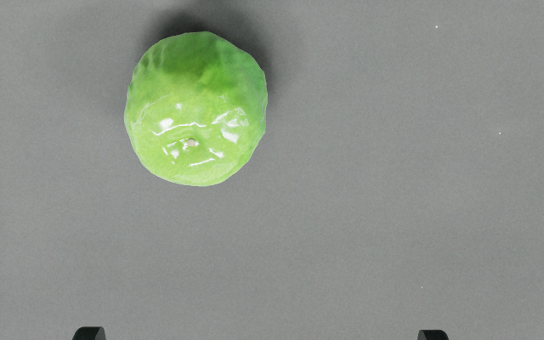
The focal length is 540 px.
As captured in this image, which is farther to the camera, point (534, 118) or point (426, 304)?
point (426, 304)

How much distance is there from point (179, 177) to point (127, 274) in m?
0.172

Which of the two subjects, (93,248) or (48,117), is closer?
(48,117)

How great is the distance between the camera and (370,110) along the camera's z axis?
32.9cm

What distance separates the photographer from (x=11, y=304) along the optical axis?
1.429 feet

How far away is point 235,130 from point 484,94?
0.519 feet

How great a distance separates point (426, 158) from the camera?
0.349 metres

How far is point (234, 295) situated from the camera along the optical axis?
16.81 inches

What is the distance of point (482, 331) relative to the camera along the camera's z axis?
45.1cm

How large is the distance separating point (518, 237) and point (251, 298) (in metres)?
0.205

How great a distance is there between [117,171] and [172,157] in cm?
10.6

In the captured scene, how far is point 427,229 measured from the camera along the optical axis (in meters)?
0.385

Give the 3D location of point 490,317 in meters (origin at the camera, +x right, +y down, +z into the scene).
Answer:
(0.178, 0.120, 0.440)

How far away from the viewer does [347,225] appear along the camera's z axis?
0.383m

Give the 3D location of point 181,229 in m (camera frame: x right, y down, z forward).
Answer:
(-0.065, 0.043, 0.387)

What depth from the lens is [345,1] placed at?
29.0 centimetres

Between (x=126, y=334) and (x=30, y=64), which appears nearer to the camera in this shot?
(x=30, y=64)

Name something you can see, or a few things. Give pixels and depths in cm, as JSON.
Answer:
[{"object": "green apple", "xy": [171, 114], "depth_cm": 25.4}]
